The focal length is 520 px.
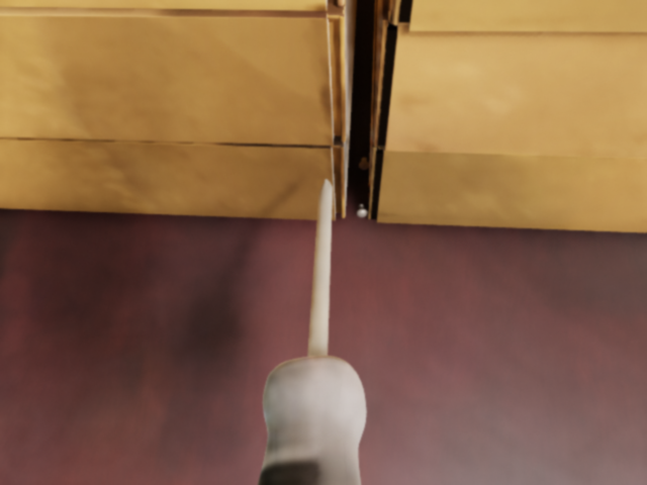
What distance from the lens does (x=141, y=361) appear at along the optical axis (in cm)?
23.8

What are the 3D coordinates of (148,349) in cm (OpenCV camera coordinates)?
(-8.2, 5.0, 24.1)

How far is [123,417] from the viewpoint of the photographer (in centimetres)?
22.8

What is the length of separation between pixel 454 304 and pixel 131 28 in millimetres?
175

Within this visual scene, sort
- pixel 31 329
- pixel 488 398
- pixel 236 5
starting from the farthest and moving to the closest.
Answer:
pixel 31 329 > pixel 488 398 > pixel 236 5

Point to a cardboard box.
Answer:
(161, 67)

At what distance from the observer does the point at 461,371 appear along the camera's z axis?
0.23m

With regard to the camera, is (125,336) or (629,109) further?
(125,336)

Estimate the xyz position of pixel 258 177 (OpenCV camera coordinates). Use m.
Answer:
(-0.029, -0.029, 0.230)

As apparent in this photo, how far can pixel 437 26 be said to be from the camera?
0.14 metres

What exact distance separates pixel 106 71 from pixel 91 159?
0.198ft

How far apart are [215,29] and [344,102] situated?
0.168ft

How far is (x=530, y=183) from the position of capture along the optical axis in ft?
0.72

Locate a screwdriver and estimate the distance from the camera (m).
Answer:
[326,444], 0.099 m

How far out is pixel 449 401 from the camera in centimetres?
22.5

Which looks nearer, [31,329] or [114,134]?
[114,134]

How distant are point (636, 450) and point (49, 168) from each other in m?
0.28

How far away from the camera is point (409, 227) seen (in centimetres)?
26.1

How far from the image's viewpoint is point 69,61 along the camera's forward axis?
0.17m
